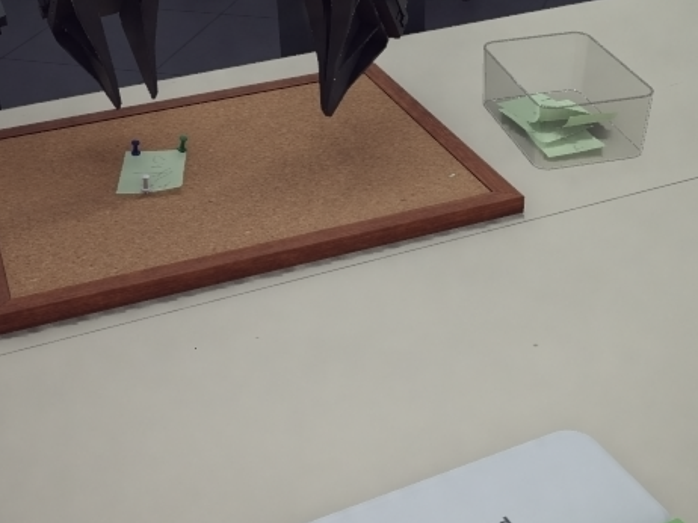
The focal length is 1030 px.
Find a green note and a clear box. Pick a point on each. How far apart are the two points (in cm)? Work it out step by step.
Green note: pixel (169, 164), depth ≈ 84.8 cm
Clear box: pixel (592, 121), depth ≈ 82.7 cm
Gap in the image plane ≈ 34.4 cm
Depth gap = 84.8 - 82.7 = 2.1 cm
Distance = √(gap in the image plane² + depth gap²) = √(34.4² + 2.1²) = 34.5 cm
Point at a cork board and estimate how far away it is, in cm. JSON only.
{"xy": [284, 201], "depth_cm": 79.3}
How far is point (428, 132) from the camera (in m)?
0.88
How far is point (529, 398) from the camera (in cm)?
61.6
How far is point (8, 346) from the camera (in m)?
0.68
